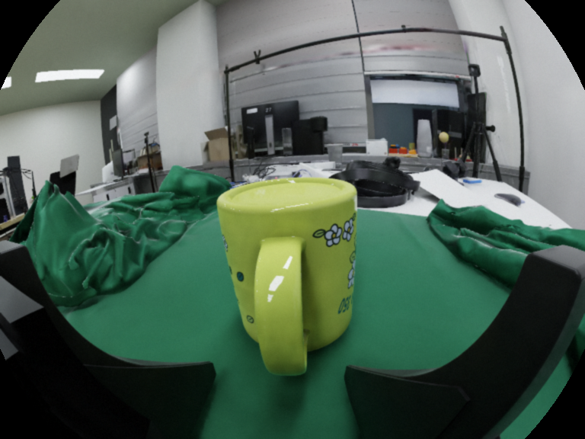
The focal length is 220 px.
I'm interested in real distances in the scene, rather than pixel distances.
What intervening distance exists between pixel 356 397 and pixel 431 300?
113mm

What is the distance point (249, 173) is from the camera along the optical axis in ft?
5.83

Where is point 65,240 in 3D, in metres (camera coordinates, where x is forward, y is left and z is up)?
(0.161, 0.270, -0.025)

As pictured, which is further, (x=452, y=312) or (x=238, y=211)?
(x=452, y=312)

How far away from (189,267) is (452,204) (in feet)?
1.79

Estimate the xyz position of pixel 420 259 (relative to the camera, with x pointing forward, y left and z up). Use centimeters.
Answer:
(21.2, -14.1, -4.4)

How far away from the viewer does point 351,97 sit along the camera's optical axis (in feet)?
5.18

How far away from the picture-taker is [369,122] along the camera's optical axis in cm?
160.6

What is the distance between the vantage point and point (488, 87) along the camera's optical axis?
2.974ft

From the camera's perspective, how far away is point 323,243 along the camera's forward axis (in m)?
0.10

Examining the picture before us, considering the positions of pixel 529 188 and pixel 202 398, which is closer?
pixel 202 398

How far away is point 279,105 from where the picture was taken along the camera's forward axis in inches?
68.36

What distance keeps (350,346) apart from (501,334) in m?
0.12

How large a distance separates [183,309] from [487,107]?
6.284 ft

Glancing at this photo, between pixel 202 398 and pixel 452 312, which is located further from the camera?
pixel 452 312

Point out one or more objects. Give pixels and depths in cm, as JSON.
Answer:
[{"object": "black coiled band", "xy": [400, 185], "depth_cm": 47.1}, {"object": "yellow mug", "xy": [308, 283], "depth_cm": 10.5}]

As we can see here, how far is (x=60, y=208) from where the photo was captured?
0.536 ft

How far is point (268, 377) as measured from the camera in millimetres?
106
